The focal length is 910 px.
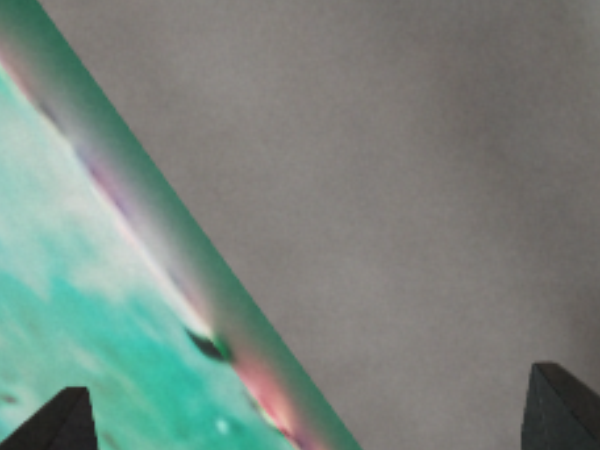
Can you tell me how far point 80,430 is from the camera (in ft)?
0.361

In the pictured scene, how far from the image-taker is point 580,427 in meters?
0.094

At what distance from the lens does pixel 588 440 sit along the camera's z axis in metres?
0.091

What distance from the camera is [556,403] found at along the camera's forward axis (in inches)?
4.01

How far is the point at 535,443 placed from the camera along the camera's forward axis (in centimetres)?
11.2

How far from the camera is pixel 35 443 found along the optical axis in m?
0.097

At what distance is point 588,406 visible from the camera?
9.7 cm

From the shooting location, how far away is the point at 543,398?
107 mm

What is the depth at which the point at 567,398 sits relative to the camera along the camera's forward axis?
99 millimetres
